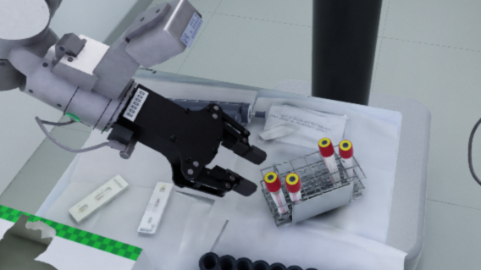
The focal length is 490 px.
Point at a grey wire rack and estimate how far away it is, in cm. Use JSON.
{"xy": [338, 197], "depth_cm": 55.5}
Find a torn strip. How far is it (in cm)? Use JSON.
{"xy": [277, 129], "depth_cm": 64.9}
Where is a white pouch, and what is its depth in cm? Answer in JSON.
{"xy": [337, 125], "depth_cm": 65.6}
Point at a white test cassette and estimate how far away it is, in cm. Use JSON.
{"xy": [97, 202], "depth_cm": 57.4}
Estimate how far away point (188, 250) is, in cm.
53.7
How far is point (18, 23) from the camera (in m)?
0.398
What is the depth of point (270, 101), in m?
0.694
